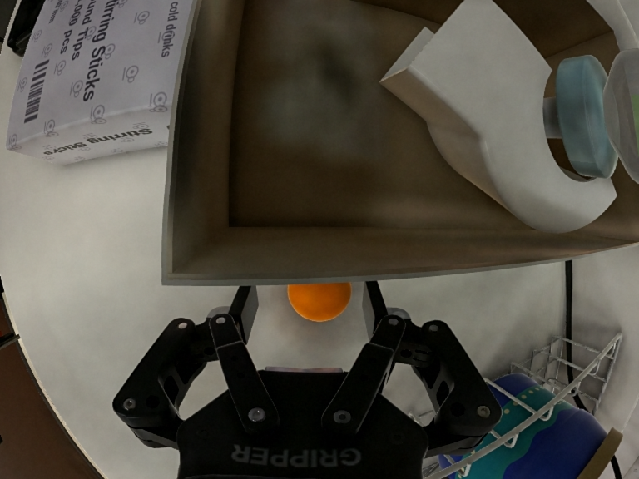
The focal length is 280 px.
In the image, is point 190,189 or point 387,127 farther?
point 387,127

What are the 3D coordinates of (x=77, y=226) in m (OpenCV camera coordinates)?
(-0.183, -0.010, 0.153)

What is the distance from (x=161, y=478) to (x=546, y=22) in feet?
1.918

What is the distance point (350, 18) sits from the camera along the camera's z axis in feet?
0.573

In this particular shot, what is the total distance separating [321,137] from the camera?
180mm

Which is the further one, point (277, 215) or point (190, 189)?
point (277, 215)

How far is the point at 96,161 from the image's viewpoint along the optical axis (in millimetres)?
153

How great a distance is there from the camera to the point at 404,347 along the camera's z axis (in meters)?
0.116

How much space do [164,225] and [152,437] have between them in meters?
0.082

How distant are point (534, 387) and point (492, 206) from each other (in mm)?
201

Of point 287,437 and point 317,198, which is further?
point 317,198

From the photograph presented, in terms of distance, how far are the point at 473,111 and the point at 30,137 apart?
9.14 inches

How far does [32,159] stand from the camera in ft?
0.447

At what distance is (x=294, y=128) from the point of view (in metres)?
0.176

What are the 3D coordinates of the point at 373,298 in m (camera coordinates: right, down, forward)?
(0.028, 0.031, 0.141)

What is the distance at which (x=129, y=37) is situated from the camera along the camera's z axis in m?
0.094

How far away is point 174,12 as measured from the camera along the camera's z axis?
97mm
